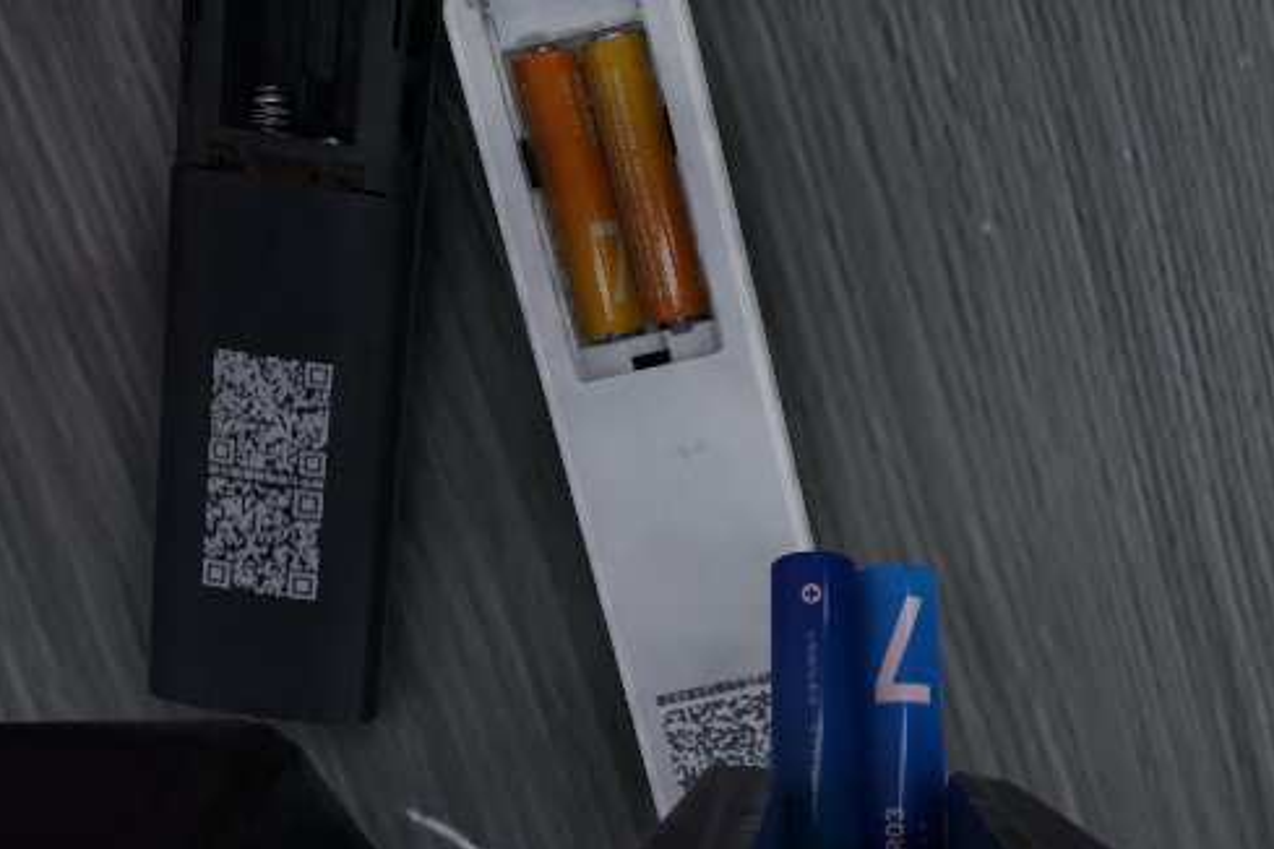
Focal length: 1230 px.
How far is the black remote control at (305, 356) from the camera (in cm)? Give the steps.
True span ≈ 4.0 cm
Endpoints: (161, 345), (408, 364)
Span in pixels = √((408 − 161)² + (364 − 345)²) = 248 px
Distance = focal length × true span ÷ span in pixels = 1230 × 4.0 ÷ 248 = 19.8 cm
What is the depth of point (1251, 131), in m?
0.206
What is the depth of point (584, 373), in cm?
19.5
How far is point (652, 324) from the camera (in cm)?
19.5
